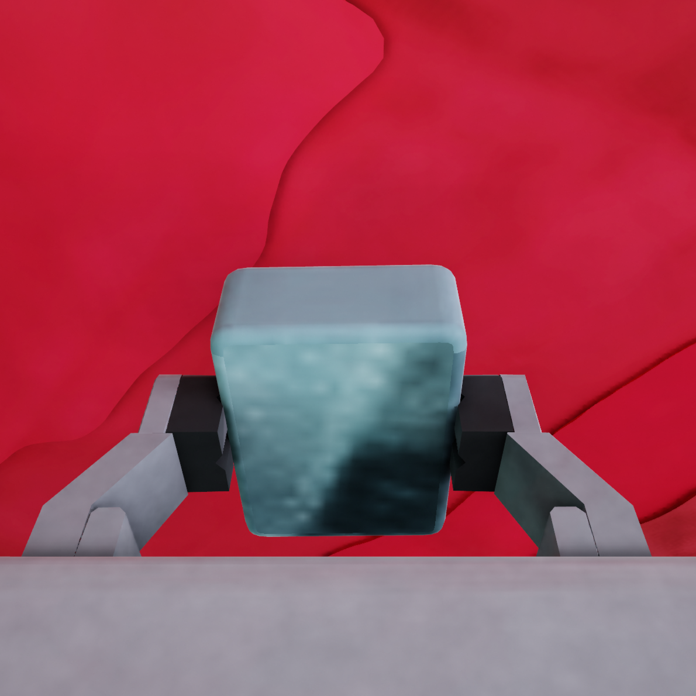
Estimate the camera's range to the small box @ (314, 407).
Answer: It's 12.9 cm away.
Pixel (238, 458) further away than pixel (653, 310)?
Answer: No
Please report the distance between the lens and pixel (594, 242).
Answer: 20.0 cm.
